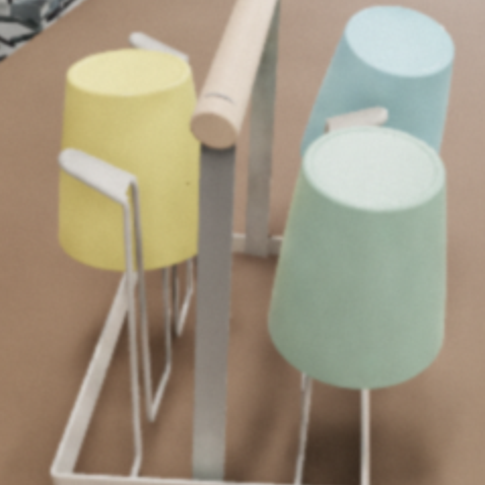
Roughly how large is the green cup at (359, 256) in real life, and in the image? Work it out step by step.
True span ≈ 10.4 cm
Edges: (352, 389), (366, 126)
Apparent span = √((366 - 352)² + (389 - 126)²) = 263 px
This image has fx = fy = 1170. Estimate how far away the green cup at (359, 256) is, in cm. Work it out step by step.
Distance = focal length × true span / apparent span = 1170 × 10.4 / 263 = 46.3 cm
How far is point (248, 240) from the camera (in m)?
0.692
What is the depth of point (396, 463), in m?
0.537
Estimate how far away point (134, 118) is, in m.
0.510
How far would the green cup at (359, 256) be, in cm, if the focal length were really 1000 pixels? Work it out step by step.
Distance = focal length × true span / apparent span = 1000 × 10.4 / 263 = 39.5 cm
